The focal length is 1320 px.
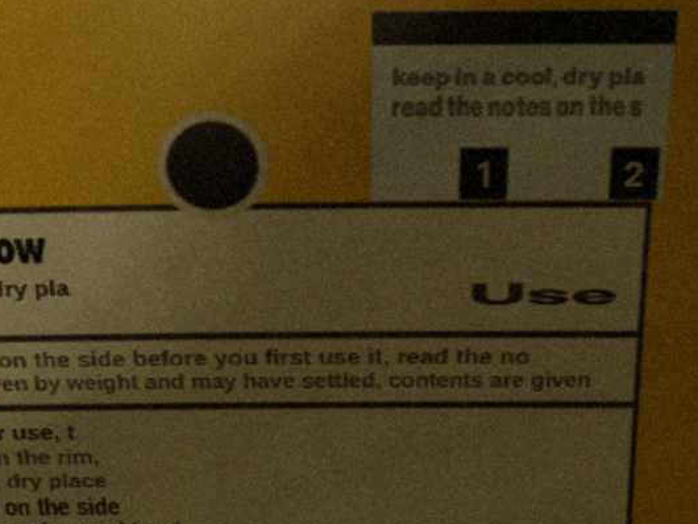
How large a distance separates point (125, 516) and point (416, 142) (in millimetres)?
39

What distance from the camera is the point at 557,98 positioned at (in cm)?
9.9

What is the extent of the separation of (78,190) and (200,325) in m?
0.014

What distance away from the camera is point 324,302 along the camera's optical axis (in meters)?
0.103

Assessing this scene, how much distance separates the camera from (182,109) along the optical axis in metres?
0.097

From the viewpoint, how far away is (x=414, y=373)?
4.13 inches

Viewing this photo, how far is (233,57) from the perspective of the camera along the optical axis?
0.096 m

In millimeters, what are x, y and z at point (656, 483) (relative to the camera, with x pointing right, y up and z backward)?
(25, -18, -110)

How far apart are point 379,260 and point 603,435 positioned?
0.024m

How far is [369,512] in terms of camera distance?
4.29 inches

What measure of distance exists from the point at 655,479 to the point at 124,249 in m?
0.047

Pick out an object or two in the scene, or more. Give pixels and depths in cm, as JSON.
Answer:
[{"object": "flat yellow box", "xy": [404, 254], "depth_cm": 10.2}]

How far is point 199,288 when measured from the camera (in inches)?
4.00

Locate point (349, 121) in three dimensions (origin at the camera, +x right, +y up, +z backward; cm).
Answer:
(0.0, 1.0, -9.8)

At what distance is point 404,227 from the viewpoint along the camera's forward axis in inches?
3.98
